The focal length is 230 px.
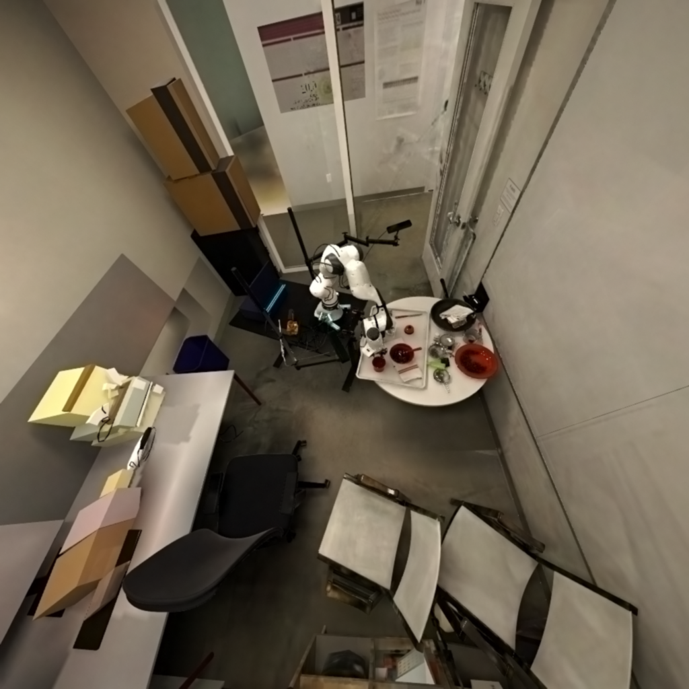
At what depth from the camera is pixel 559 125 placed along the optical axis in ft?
3.458

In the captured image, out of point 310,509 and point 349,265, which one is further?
point 310,509

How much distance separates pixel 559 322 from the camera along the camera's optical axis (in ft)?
3.748

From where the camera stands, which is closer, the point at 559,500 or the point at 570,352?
the point at 570,352

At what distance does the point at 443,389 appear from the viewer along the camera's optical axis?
57.56 inches

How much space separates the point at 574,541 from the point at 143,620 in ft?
7.004

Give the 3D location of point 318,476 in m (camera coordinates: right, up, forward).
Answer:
(-0.219, -1.113, 1.948)

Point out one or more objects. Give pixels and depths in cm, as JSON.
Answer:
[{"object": "red plate", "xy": [484, 354], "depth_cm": 153.9}, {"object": "black frying pan", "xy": [437, 319], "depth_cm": 174.3}, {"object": "guest chair", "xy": [585, 650], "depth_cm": 91.9}, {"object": "office chair", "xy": [251, 495], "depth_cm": 152.0}]

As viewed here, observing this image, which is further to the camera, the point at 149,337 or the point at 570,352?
the point at 149,337

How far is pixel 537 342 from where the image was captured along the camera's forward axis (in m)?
1.300

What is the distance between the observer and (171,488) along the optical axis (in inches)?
54.24

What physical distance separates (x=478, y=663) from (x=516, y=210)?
256.6cm

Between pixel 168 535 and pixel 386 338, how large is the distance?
1.731 meters

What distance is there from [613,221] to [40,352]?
9.349 ft

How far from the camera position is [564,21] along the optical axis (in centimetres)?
99.7

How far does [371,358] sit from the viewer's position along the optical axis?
164.5 centimetres

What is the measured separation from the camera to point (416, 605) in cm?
102.3

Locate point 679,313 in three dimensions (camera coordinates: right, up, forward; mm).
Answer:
(1017, 95, 698)
